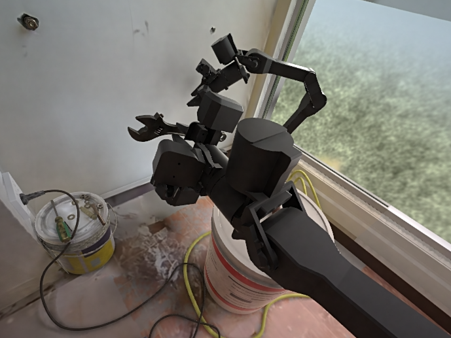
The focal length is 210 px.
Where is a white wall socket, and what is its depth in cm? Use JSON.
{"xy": [17, 202], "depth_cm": 47.7}
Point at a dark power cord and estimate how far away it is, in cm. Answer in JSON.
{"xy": [201, 311], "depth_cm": 65.9}
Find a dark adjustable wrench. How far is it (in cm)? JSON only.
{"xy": [156, 129], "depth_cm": 32.7}
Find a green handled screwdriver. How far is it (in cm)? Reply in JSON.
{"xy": [64, 236], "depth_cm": 53.6}
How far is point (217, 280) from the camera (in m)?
0.596
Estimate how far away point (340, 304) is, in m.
0.178
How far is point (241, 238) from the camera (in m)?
0.264
